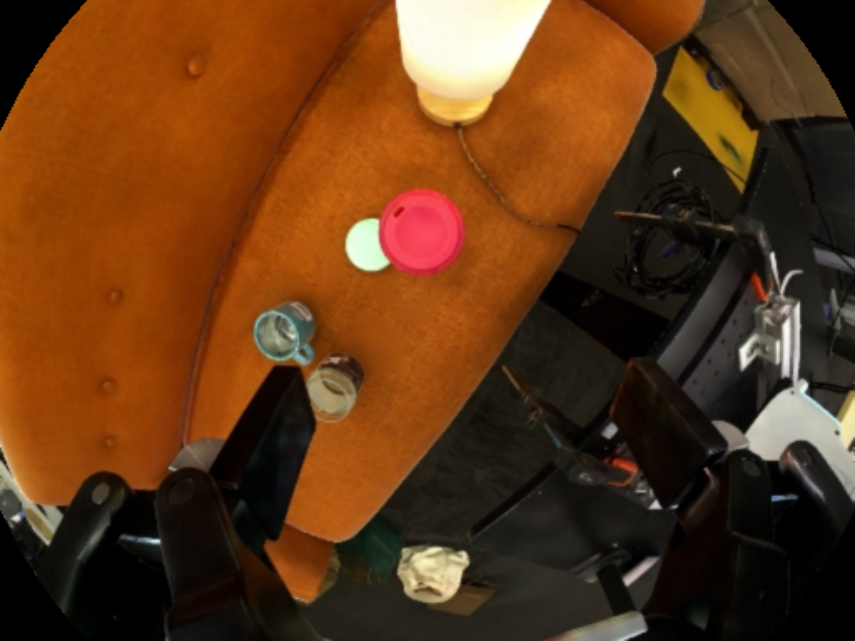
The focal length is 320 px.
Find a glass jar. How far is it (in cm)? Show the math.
Position in the image: (334, 381)
Opposite edges: (310, 375), (357, 398)
Size in pixels = √((357 - 310)² + (398 - 375)²) = 52 px
Physical size ≈ 8.1 cm
Distance from the camera = focal length × physical size / size in pixels = 320 × 8.1 / 52 = 49.8 cm
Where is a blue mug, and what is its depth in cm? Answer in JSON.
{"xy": [291, 334], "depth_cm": 54.0}
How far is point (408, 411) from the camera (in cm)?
59.7
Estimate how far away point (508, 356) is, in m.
1.05
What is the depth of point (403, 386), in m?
0.58
